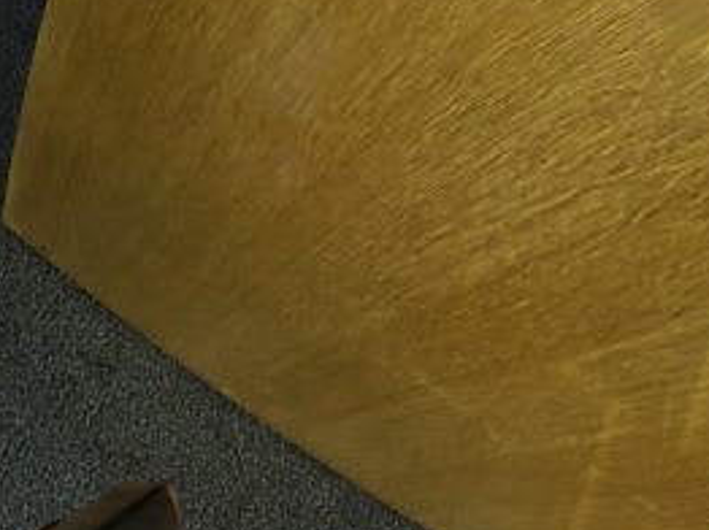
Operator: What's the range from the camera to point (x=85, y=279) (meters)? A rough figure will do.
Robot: Depth: 1.03 meters.
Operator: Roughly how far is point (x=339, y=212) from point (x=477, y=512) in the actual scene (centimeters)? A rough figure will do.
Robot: 58 centimeters or so.
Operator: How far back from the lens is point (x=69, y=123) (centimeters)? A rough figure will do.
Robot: The camera is 72 centimeters from point (x=69, y=123).
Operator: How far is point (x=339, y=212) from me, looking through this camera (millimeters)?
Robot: Depth: 617 millimeters.
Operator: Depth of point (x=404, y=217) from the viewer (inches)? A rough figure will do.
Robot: About 23 inches from the camera.
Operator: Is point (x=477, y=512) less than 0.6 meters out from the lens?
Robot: No
